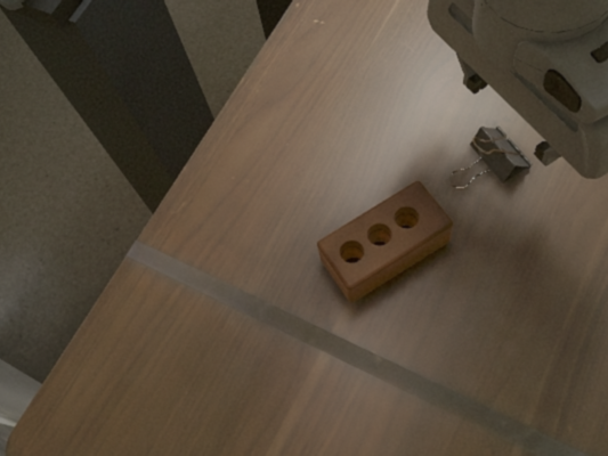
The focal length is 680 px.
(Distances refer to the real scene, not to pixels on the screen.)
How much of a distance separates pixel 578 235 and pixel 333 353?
244mm

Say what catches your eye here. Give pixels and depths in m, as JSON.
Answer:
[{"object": "binder clip", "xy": [495, 144], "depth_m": 0.631}, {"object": "brown block", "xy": [361, 237], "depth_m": 0.592}]

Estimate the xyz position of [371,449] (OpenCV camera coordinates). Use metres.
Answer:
(0.055, 0.182, 0.558)

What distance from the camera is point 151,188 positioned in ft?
4.127

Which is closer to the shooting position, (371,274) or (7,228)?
(371,274)

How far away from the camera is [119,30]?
2.857ft

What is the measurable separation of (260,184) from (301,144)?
0.059 metres

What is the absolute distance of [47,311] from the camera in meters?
1.600

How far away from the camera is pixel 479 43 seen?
481mm

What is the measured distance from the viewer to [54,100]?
6.097 ft

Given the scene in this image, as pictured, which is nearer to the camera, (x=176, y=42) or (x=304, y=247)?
(x=304, y=247)

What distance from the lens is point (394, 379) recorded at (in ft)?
1.901

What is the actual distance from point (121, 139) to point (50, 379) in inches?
21.89

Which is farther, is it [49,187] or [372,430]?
[49,187]

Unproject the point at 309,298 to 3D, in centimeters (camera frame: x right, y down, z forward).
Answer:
(0.5, 6.4, 61.8)

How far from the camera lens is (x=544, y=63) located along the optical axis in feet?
1.448

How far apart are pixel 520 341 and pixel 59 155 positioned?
1488mm

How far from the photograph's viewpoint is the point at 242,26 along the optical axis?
1887 millimetres
